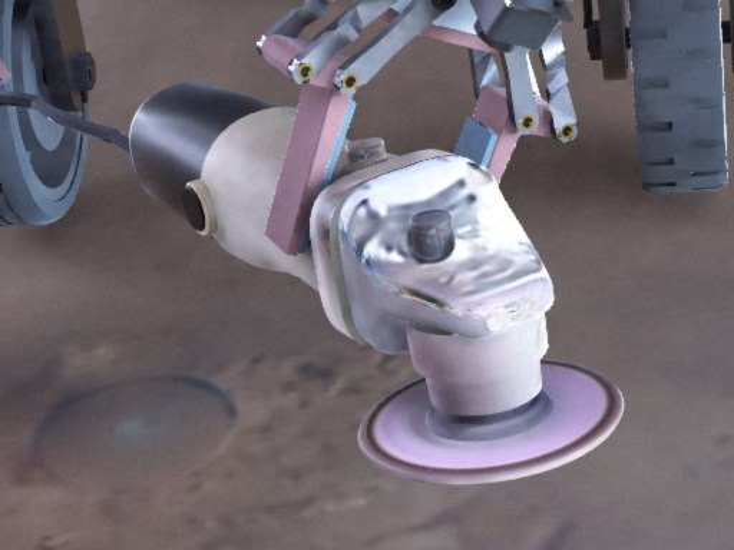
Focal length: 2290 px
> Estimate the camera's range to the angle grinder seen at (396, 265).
Somewhere near 784 mm.
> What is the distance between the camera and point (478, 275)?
The depth is 775 mm.
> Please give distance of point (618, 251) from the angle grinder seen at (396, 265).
431 mm or so.
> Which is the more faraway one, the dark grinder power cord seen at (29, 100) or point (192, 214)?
The dark grinder power cord seen at (29, 100) lies farther out.
